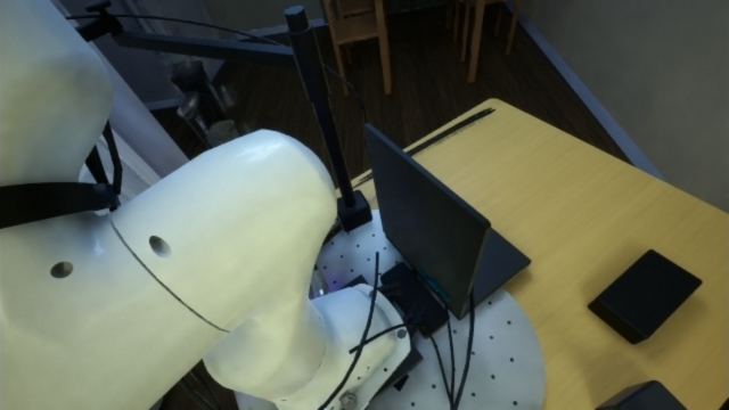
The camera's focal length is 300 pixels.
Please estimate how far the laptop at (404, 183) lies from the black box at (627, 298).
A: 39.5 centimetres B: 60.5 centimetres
A
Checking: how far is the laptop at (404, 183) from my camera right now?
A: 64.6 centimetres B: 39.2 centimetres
B
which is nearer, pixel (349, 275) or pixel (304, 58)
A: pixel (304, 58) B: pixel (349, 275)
A
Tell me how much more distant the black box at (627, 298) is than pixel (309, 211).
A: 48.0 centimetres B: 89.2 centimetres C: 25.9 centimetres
C
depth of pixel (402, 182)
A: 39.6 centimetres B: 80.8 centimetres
A
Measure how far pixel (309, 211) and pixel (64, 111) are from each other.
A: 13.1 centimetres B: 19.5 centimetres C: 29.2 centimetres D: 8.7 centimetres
A
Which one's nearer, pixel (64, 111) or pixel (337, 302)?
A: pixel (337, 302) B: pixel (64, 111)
B
